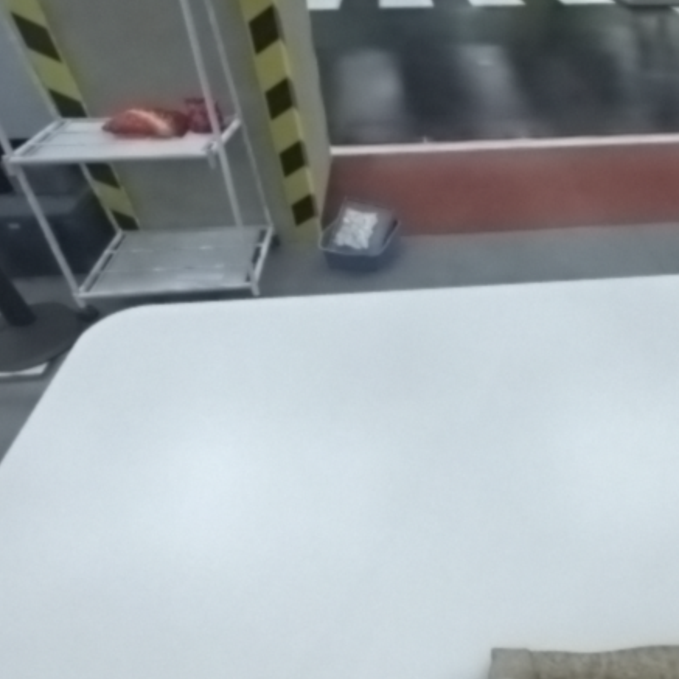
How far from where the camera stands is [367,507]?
26.5cm

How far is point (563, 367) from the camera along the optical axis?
317 millimetres

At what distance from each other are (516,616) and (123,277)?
187.3 cm

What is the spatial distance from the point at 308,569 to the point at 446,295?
22.4 centimetres

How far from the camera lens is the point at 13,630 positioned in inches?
9.98

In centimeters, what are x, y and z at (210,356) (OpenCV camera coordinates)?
(-7.3, 1.8, 37.9)

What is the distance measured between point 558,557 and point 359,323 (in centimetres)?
21.0

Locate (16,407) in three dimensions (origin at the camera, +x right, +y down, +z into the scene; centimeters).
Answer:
(-79.5, 21.2, 162.7)

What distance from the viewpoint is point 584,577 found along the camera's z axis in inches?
8.39

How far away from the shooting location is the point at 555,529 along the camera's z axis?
0.768 feet

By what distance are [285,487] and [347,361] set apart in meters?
0.099

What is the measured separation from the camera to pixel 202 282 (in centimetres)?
184.2

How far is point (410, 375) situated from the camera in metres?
0.334

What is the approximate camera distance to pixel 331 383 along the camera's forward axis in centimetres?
34.1
